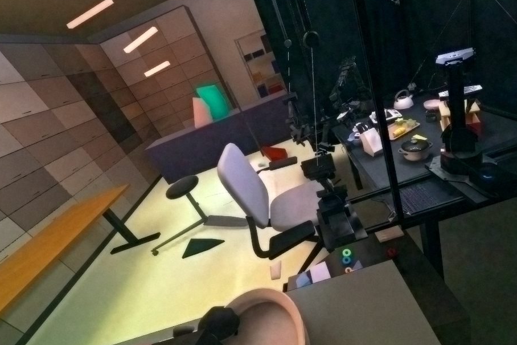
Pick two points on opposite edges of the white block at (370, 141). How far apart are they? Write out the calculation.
Actual size ~ 14.0 cm
Opposite edges: (366, 131), (377, 155)
Apparent size = sqrt((377 - 366)**2 + (155 - 131)**2) = 26 px
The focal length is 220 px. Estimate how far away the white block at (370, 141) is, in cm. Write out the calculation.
Depth = focal length * actual size / apparent size = 220 * 14.0 / 26 = 118.5 cm
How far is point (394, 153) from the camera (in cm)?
118.1
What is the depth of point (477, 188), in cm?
77.0
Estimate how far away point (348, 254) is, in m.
1.003
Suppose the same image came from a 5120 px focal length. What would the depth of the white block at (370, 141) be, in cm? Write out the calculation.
Depth = focal length * actual size / apparent size = 5120 * 14.0 / 26 = 2756.9 cm
